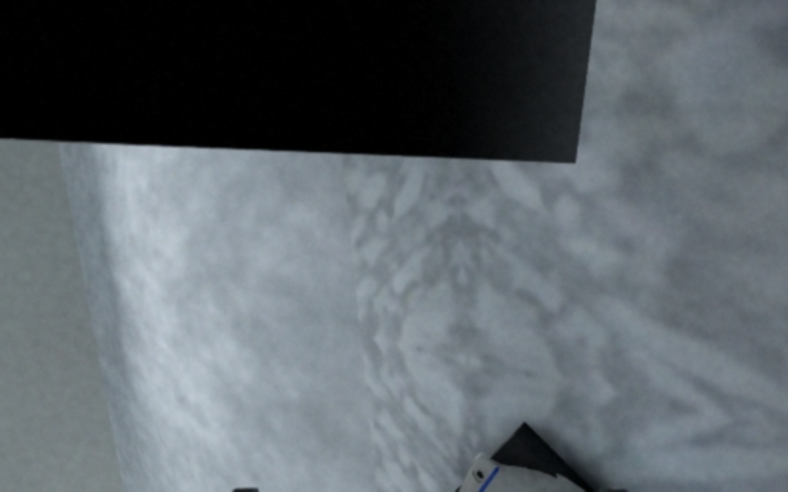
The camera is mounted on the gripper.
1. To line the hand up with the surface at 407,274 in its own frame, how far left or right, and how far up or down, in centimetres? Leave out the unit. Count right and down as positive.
(0.7, 12.9)
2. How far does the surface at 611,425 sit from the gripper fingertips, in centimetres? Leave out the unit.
30.8
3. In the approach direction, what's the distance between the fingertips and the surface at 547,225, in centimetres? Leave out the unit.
25.1
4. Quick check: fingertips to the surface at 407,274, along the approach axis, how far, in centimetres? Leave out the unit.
33.3
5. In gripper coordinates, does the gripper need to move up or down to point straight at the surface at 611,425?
down
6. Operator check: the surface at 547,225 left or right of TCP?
right
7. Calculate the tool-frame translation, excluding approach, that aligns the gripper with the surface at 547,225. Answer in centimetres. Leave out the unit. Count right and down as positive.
(13.1, 3.0)
